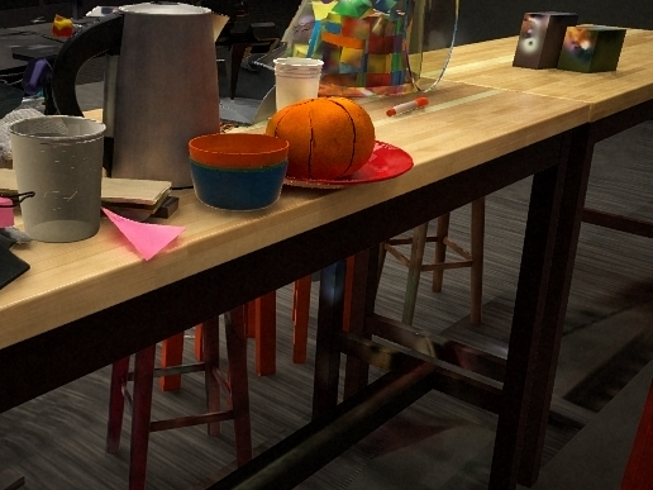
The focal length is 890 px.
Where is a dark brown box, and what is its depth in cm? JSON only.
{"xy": [542, 53], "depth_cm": 215.4}
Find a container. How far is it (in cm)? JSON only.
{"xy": [68, 143], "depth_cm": 87.2}
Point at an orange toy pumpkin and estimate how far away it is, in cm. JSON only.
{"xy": [306, 127], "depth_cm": 112.8}
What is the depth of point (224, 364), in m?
2.703
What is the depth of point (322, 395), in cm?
234.0
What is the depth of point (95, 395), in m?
2.506
